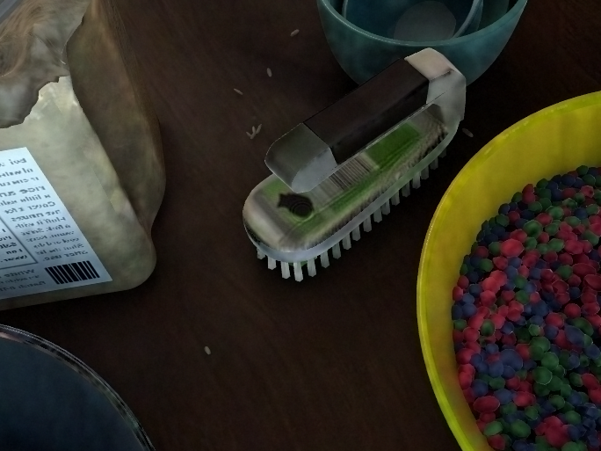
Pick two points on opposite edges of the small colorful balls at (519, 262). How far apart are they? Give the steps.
Physical size ≈ 3.9 cm
Endpoints: (477, 235), (574, 298)
Apparent size = √((574 − 477)² + (298 − 235)²) = 116 px
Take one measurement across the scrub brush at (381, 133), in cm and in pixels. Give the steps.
Physical size ≈ 10.2 cm
Endpoints: (254, 244), (457, 69)
Apparent size = √((457 − 254)² + (244 − 69)²) = 268 px
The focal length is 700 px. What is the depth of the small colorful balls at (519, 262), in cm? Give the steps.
Distance = focal length × physical size / apparent size = 700 × 3.9 / 116 = 23.5 cm
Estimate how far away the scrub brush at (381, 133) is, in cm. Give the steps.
Distance = focal length × physical size / apparent size = 700 × 10.2 / 268 = 26.6 cm
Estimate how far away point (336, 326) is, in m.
0.283
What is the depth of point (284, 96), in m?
0.342
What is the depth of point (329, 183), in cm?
28.1
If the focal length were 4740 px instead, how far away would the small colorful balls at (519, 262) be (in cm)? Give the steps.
Distance = focal length × physical size / apparent size = 4740 × 3.9 / 116 = 159.4 cm
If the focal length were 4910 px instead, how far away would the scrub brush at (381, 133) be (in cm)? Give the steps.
Distance = focal length × physical size / apparent size = 4910 × 10.2 / 268 = 186.9 cm
